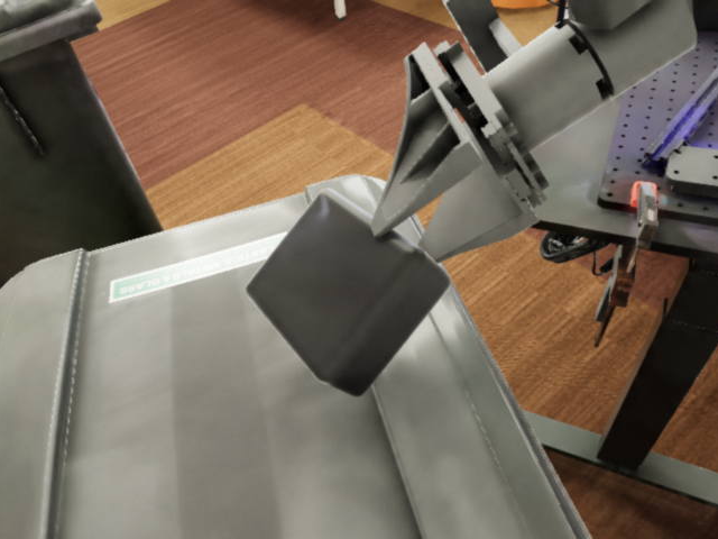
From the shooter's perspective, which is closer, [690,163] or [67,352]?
[67,352]

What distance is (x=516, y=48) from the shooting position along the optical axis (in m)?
0.354

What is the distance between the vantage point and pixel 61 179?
972 millimetres

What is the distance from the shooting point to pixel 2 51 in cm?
77.2

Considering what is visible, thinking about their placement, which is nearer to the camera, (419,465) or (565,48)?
(565,48)

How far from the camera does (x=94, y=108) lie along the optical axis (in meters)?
0.945

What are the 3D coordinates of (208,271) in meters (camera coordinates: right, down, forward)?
(-0.149, 0.002, 0.528)

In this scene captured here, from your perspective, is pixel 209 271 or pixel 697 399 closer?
pixel 209 271

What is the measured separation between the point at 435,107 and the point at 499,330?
4.092ft

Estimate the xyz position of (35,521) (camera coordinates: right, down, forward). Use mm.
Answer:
(-222, 173, 362)

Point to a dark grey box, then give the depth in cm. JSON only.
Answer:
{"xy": [356, 286], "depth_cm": 32.9}

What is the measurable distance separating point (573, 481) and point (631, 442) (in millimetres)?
196

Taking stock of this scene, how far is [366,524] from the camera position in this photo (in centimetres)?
35.6

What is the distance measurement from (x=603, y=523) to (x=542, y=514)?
988mm

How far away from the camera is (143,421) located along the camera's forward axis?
422 millimetres

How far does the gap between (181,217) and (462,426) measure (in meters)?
1.830

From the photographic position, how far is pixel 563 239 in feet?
2.792

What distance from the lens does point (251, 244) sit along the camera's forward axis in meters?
0.546
